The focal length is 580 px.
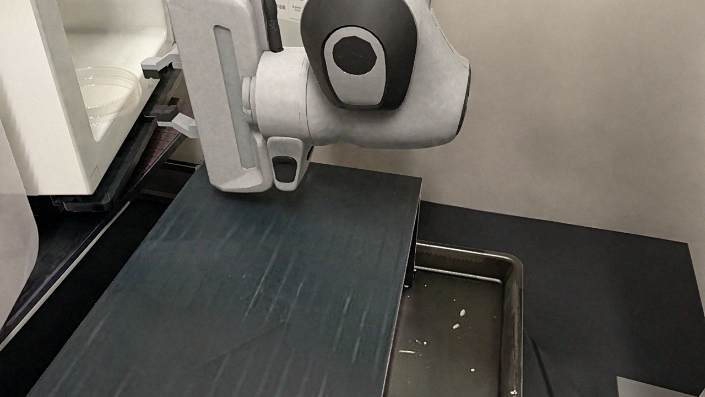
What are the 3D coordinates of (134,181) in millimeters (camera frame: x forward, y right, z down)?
(613, -231, -18)

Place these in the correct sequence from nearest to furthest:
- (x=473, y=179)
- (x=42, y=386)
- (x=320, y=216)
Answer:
(x=42, y=386) < (x=320, y=216) < (x=473, y=179)

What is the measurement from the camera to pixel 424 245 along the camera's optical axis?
2.398ft

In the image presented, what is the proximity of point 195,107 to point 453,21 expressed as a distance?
0.343 metres

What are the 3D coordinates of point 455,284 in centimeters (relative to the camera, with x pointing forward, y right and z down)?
(72.2, 12.9, 10.7)

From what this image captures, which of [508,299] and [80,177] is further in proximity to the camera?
[508,299]

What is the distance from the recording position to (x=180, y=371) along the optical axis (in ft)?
1.421

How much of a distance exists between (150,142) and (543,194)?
20.77 inches

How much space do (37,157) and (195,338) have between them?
20.6cm

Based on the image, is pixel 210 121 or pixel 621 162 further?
pixel 621 162

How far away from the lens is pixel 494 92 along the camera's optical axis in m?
0.746

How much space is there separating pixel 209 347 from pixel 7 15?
285mm

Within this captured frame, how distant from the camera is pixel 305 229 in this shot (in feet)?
1.869

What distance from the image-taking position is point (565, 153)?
0.771 m

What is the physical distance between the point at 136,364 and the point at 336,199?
0.845 feet

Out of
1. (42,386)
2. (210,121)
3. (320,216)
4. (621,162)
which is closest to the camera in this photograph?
(42,386)

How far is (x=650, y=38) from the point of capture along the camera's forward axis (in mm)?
665

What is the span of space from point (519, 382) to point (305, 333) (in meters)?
0.238

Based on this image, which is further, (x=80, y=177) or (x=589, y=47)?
(x=589, y=47)

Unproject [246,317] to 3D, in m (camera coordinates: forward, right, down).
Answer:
(0.477, -0.087, 0.098)

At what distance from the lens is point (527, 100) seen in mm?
742

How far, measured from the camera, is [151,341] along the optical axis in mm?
455

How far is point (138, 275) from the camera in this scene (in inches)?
20.11
